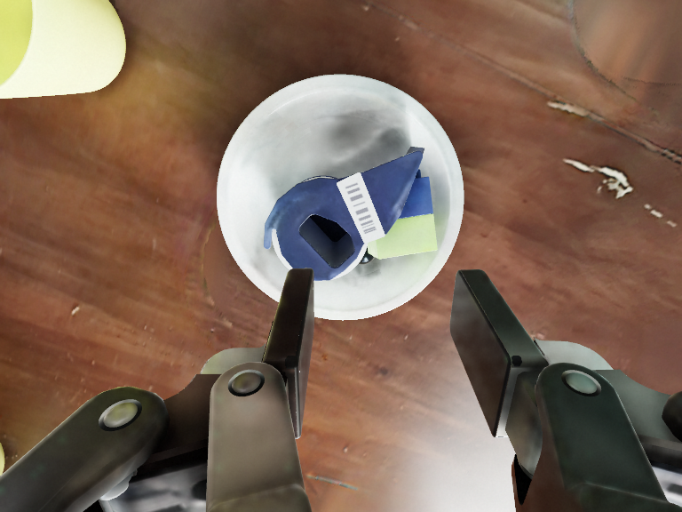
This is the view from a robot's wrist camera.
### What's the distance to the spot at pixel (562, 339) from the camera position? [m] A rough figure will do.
Approx. 0.28 meters

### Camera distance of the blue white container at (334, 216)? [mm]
Approx. 194 millimeters

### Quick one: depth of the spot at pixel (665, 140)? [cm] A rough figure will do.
Approx. 24 centimeters

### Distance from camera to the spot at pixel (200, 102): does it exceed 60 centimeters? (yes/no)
No

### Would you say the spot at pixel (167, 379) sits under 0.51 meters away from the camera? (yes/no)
Yes

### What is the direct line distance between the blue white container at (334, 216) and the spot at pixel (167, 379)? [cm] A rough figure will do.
Approx. 20 centimeters

